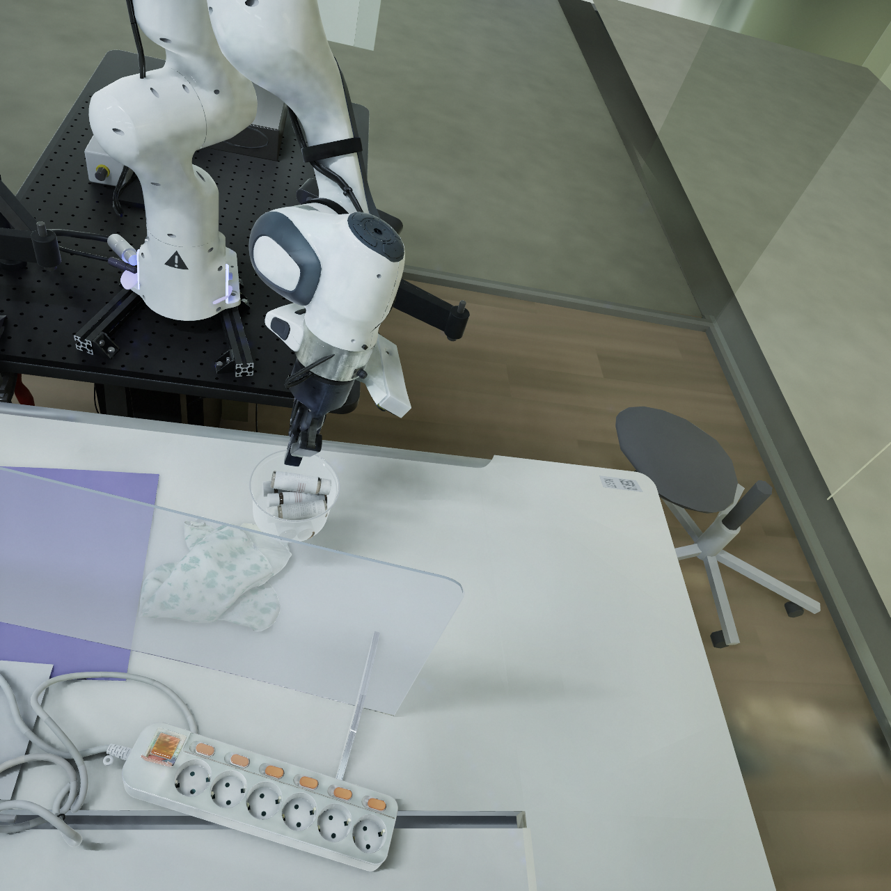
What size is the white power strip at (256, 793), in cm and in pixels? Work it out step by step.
Actual span: about 33.9 cm
Endpoints: (108, 747), (391, 836)
Span in the image = sqrt((391 - 108)^2 + (836 - 747)^2) = 297 px
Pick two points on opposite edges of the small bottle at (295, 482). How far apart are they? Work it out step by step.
Actual span: about 6.5 cm
Endpoints: (271, 479), (320, 486)
Span in the image = sqrt((320 - 271)^2 + (486 - 479)^2) = 49 px
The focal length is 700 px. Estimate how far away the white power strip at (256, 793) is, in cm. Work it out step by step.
Depth = focal length * actual span / span in the image = 700 * 33.9 / 297 = 79.9 cm
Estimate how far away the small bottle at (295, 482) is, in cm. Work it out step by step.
Depth = focal length * actual span / span in the image = 700 * 6.5 / 49 = 92.9 cm
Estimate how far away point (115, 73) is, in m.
1.774
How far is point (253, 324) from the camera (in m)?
1.293
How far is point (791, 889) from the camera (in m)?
1.597
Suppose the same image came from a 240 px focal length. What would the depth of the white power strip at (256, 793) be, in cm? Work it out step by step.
Depth = focal length * actual span / span in the image = 240 * 33.9 / 297 = 27.4 cm
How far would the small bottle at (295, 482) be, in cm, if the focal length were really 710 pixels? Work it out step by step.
Depth = focal length * actual span / span in the image = 710 * 6.5 / 49 = 94.2 cm
